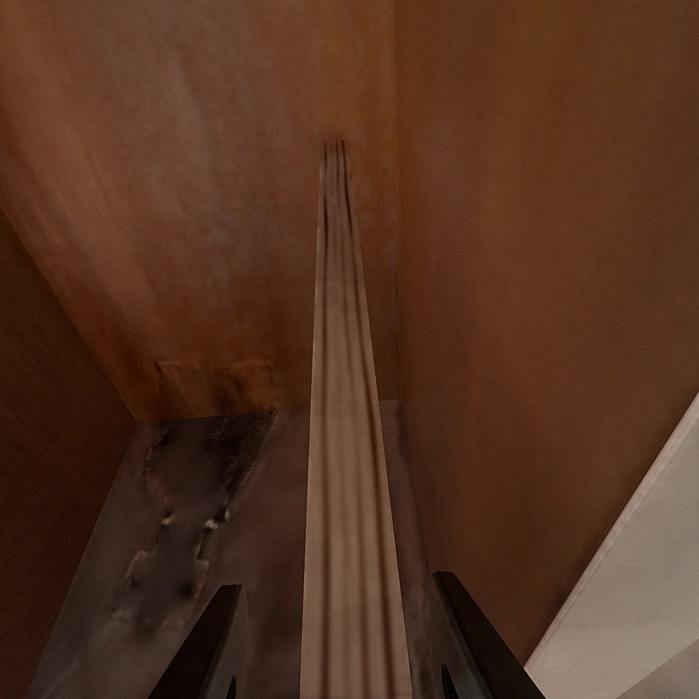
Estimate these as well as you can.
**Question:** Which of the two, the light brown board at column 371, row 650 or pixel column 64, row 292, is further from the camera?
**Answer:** pixel column 64, row 292

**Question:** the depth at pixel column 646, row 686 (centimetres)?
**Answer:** 12.6 cm

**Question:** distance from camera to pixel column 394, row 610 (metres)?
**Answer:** 0.072 m

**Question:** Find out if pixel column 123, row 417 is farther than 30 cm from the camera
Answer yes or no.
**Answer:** yes

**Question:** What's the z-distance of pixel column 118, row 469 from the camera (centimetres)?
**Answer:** 43.0 cm

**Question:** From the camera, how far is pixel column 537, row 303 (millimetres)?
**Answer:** 86 mm

